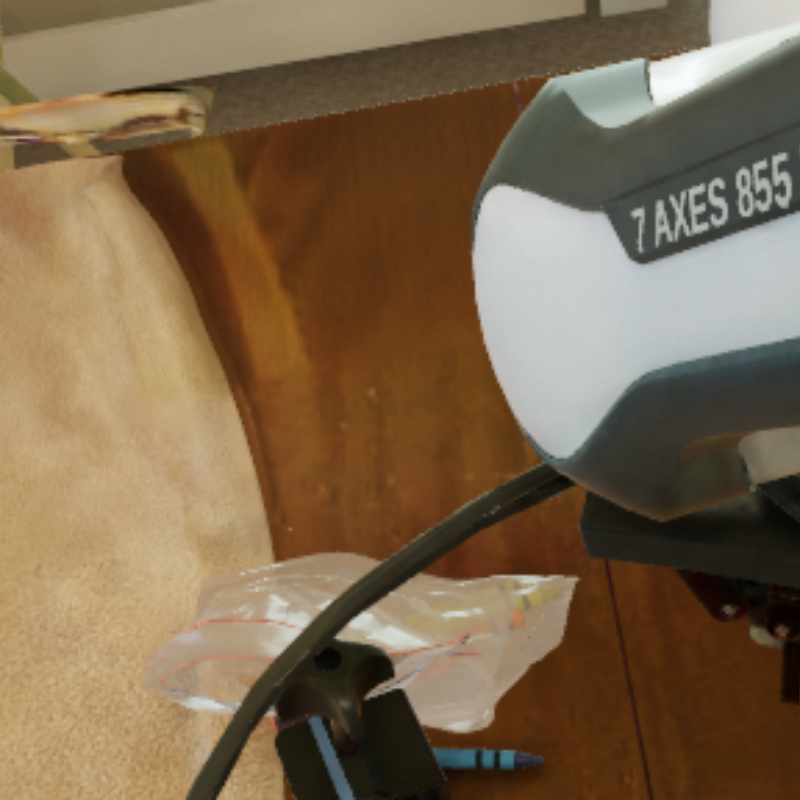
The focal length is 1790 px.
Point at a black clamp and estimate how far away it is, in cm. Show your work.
Position in the image: (370, 756)
Edges: (294, 799), (432, 747)
Size in the image = √((432 − 294)² + (799 − 747)²) = 147 px
True size ≈ 5.4 cm
Distance = focal length × true size ÷ size in the image = 1790 × 5.4 ÷ 147 = 65.8 cm
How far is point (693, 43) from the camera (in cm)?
233.9
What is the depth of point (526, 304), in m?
0.374
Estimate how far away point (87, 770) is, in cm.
76.3
